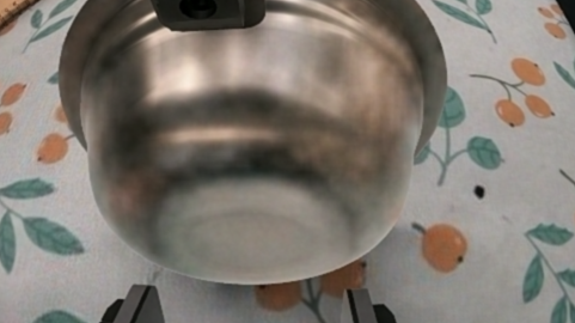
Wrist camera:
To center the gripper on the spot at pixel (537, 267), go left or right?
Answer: right
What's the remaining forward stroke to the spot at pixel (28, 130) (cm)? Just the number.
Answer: 11.3
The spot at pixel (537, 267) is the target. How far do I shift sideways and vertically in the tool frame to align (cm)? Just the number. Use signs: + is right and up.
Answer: (14.2, -2.3)
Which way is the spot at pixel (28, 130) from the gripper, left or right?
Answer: left
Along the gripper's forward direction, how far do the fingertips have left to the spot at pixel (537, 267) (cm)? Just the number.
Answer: 4.5
